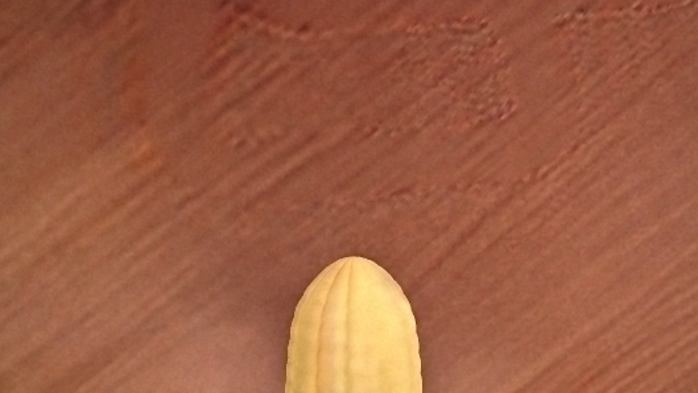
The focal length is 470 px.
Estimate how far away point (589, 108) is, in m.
0.135
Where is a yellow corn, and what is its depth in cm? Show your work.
Position in the image: (366, 335)
Edges: (285, 389), (421, 389)
Apparent size = 421 - 285 = 136 px
Actual size ≈ 2.9 cm
Depth = focal length · actual size / apparent size = 470 · 2.9 / 136 = 10.0 cm
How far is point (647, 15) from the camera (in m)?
0.134
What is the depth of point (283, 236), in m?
0.134
